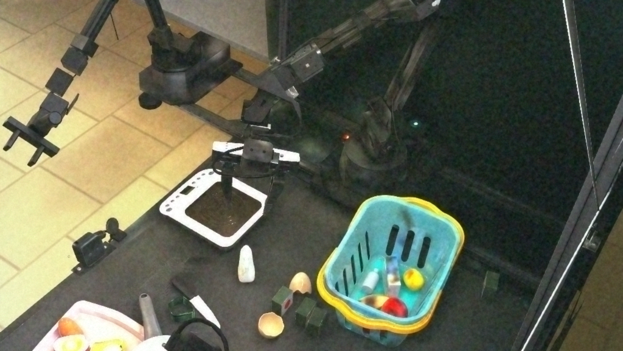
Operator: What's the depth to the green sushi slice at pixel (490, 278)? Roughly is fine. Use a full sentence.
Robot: In this image, the depth of the green sushi slice at pixel (490, 278) is roughly 1.3m.
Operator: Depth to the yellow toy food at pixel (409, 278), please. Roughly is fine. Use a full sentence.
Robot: Measured from the camera, the yellow toy food at pixel (409, 278) is 1.3m away.
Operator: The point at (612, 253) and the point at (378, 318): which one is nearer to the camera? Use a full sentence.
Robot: Between the point at (378, 318) and the point at (612, 253), the nearer to the camera turns out to be the point at (378, 318).
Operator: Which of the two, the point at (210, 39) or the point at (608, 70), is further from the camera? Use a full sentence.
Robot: Comparing how far the point at (210, 39) and the point at (608, 70) are from the camera, the farther is the point at (210, 39).
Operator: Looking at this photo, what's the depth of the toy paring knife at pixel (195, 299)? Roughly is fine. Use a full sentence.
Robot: In this image, the depth of the toy paring knife at pixel (195, 299) is roughly 1.3m.
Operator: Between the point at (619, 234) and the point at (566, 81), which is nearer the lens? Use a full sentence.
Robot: Of the point at (566, 81) and the point at (619, 234), nearest the camera position is the point at (566, 81).
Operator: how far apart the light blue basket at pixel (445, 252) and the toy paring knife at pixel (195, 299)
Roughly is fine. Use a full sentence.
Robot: Measured point to point, the light blue basket at pixel (445, 252) and the toy paring knife at pixel (195, 299) are 0.4m apart.
